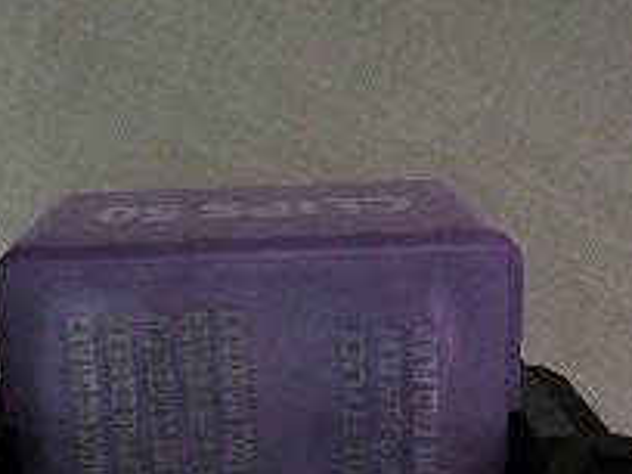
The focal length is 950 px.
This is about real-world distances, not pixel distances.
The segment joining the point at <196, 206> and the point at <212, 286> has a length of 1 inch.
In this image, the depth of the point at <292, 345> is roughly 5 inches.
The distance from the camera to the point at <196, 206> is 5 inches.
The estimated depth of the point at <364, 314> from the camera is 5 inches.
